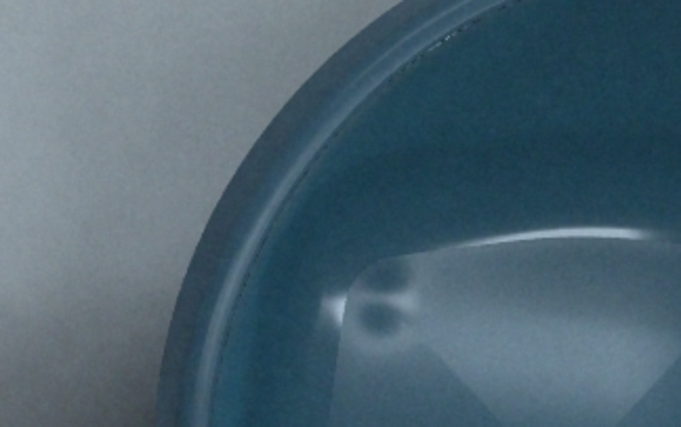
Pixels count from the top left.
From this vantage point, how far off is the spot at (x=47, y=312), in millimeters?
149 millimeters
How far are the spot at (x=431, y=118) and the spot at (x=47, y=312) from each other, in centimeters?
5.9 centimeters
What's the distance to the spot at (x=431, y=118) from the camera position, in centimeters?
13.7 centimeters
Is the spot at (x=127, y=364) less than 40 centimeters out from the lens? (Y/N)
Y
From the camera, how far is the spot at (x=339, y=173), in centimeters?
14.8 centimeters
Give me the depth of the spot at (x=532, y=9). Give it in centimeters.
10.1 centimeters
